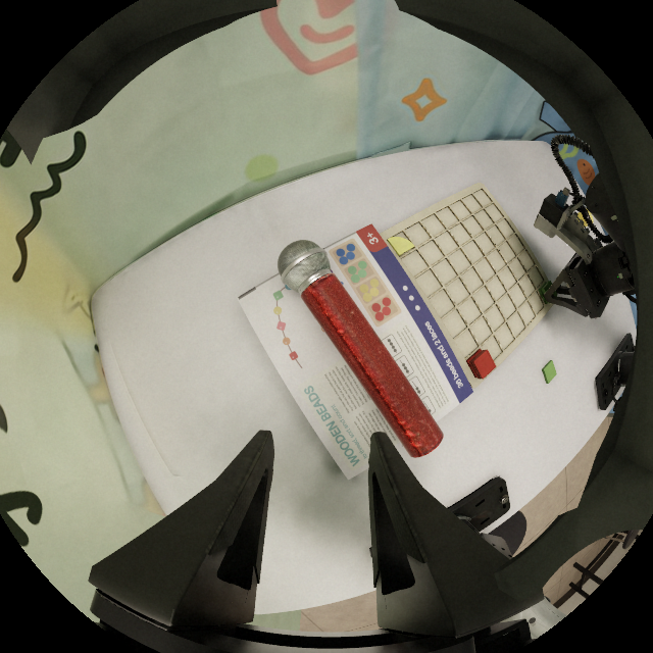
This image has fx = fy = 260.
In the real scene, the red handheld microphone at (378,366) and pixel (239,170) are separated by 10.7in, point to point.
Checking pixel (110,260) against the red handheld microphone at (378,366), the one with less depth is the red handheld microphone at (378,366).
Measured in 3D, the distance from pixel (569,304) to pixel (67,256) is 25.3in.
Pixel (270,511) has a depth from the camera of 9.9in.
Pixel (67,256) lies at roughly 7.9in from the camera.
